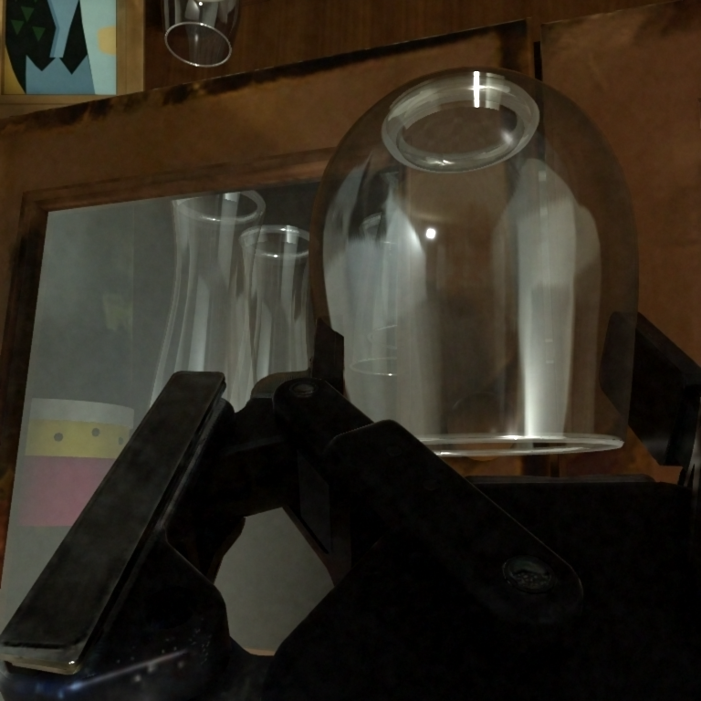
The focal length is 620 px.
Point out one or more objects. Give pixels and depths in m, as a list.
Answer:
- stemless glass [522,235]: 0.125 m

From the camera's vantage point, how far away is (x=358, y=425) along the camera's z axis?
4.04 inches

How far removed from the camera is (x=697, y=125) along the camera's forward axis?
24.8 cm

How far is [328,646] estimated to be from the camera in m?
0.07

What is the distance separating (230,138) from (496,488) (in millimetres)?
272

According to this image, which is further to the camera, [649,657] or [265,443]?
[265,443]

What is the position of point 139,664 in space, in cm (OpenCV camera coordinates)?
(-2.2, 3.3, 6.4)

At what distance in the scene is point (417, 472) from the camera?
85mm

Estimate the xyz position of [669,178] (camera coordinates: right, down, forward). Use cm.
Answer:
(12.7, -6.9, 24.7)

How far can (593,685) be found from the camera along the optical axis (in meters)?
0.06

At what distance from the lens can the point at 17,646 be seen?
0.06 m

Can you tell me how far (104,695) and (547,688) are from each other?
4.5 centimetres

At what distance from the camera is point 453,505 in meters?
0.08

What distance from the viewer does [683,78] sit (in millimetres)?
254

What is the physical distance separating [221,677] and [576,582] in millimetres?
41

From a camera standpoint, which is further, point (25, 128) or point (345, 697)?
point (25, 128)

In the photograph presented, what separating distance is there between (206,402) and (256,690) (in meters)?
0.05

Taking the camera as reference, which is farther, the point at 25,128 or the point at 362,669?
the point at 25,128
